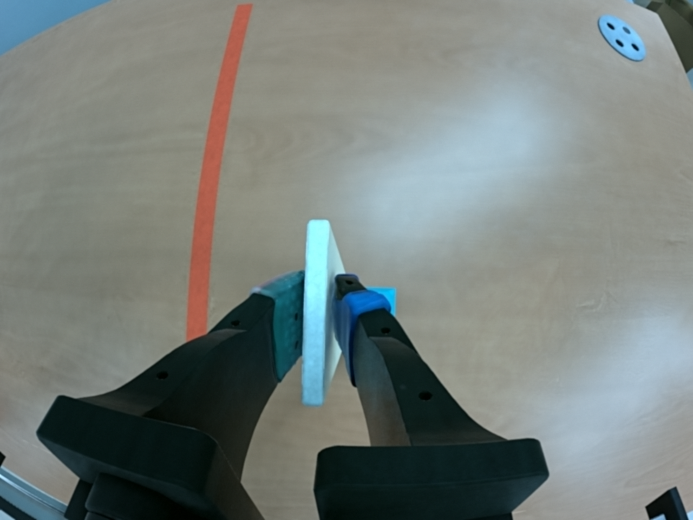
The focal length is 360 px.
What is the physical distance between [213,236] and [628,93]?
1.566 feet

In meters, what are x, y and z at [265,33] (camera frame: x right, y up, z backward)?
(-0.088, 0.246, -0.327)

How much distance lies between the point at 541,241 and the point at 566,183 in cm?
6.6

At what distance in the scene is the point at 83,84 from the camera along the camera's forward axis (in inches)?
13.46

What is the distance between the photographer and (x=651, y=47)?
301mm

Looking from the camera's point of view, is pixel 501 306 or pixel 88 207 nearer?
pixel 501 306

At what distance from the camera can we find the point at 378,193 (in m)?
0.293

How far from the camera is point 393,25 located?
31.8cm

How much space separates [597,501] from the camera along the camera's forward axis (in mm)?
236

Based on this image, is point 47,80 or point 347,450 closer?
point 347,450

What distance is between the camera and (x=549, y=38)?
0.307 meters

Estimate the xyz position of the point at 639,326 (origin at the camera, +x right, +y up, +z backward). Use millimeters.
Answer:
(282, -64, -259)

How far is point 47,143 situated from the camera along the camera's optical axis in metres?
0.334

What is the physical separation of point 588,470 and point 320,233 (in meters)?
0.349

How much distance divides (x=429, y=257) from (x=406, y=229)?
0.095 ft

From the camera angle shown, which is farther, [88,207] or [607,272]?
[88,207]

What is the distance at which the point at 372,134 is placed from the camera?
30.1 centimetres
